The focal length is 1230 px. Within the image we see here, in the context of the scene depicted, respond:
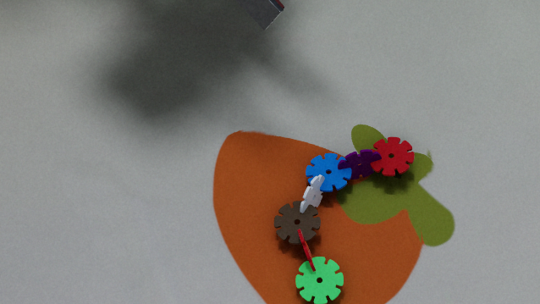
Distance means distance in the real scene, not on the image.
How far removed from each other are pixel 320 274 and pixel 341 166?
0.276 feet

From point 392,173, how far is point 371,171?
0.022 metres

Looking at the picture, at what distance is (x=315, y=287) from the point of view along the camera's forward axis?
0.852 m

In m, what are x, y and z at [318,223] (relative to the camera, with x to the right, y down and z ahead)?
(0.034, 0.050, 0.869)

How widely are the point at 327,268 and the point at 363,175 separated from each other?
3.38 inches

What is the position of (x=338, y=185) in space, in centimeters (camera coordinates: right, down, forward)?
(5.0, 2.4, 88.4)

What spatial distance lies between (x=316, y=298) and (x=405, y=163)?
12.0 centimetres

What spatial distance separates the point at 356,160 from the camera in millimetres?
887

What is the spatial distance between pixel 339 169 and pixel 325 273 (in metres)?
0.082

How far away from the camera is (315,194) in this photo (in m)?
0.881

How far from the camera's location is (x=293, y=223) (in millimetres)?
871

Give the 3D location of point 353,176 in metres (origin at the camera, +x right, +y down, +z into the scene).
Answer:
(0.061, 0.018, 0.902)

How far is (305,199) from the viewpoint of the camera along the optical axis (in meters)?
0.871

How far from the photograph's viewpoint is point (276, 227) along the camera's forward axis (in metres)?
0.872

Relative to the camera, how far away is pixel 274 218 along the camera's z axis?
0.875 meters

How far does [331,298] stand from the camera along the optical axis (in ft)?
2.784

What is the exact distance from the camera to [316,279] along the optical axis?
0.854m
